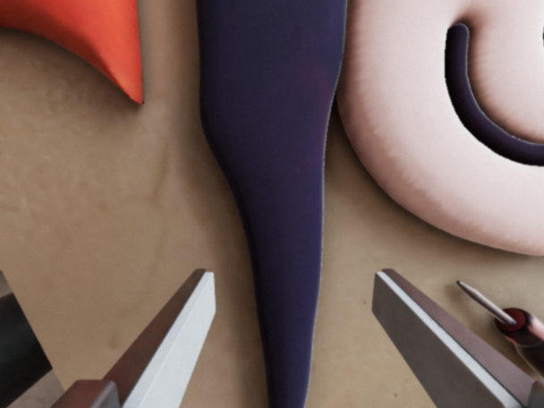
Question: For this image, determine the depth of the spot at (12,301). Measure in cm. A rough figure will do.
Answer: 35 cm

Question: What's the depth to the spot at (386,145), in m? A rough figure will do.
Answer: 0.12 m

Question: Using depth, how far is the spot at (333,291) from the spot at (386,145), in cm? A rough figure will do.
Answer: 10 cm

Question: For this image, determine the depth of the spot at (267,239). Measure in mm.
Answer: 119 mm

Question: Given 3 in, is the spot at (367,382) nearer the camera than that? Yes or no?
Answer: No

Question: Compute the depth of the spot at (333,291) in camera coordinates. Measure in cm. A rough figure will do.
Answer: 15 cm

